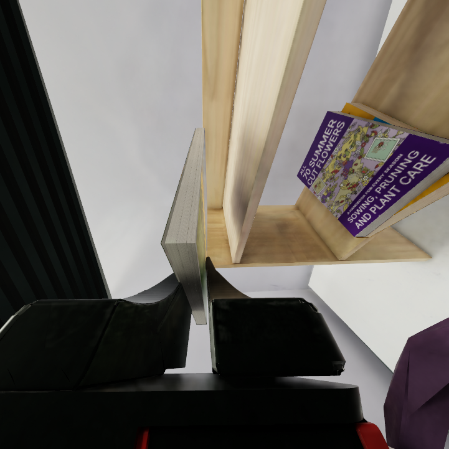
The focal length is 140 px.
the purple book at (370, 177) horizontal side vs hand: Right
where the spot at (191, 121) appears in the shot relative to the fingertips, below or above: Above
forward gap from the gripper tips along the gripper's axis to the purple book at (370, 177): 10.8 centimeters
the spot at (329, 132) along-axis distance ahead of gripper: 22.5 centimeters
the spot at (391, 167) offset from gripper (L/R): Right by 23.6 centimeters
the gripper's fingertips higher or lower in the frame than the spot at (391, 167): Lower
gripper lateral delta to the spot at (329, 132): Right by 23.3 centimeters
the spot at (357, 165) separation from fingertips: 27.4 centimeters
